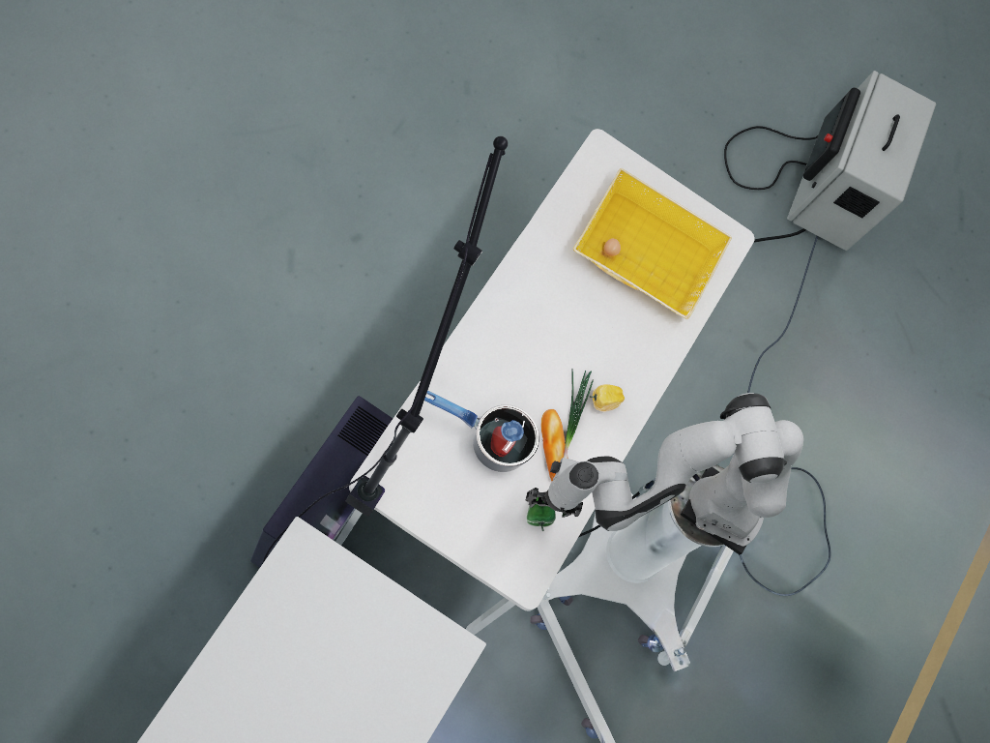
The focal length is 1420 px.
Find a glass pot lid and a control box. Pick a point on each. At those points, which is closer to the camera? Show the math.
Glass pot lid: at (511, 434), depth ≈ 379.7 cm
Control box: at (879, 176), depth ≈ 493.1 cm
Depths: 379.7 < 493.1
Closer to the camera: glass pot lid
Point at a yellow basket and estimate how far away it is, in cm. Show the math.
Pixel: (678, 259)
Edge pixels: (595, 209), (711, 277)
Apparent span = √((711 - 595)² + (277 - 209)²) = 134 px
True span ≈ 39.6 cm
Depth = focal length · true span / apparent span = 1420 · 39.6 / 134 = 419.6 cm
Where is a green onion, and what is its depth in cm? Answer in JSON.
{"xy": [571, 424], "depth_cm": 396.7}
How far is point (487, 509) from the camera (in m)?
3.839
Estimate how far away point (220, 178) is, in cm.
480.1
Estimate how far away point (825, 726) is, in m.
4.668
